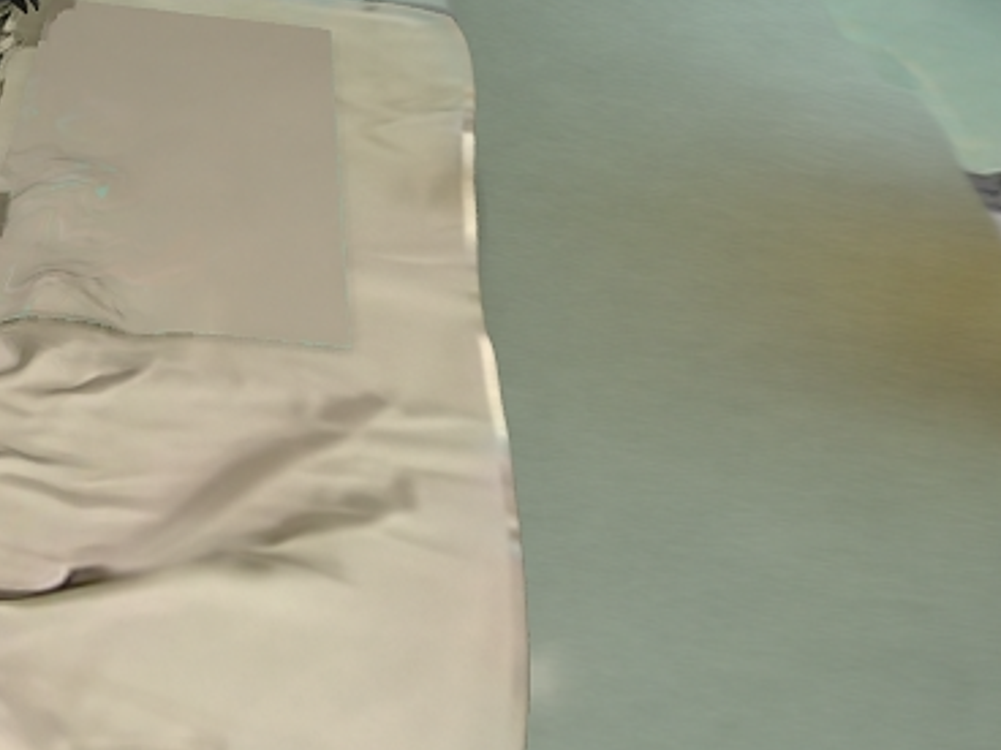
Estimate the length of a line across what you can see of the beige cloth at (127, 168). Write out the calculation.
Physical size ≈ 42.1 cm
Opposite edges: (3, 161), (339, 180)
Size in the image = √((339 − 3)² + (180 − 161)²) = 337 px
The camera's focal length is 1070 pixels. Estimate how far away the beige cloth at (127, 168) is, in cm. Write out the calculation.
Depth = focal length × physical size / size in the image = 1070 × 42.1 / 337 = 133.7 cm
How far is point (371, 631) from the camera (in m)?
0.982
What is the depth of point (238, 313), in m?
1.214
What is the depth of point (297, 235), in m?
1.336
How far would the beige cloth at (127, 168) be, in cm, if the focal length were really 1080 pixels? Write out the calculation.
Depth = focal length × physical size / size in the image = 1080 × 42.1 / 337 = 134.9 cm
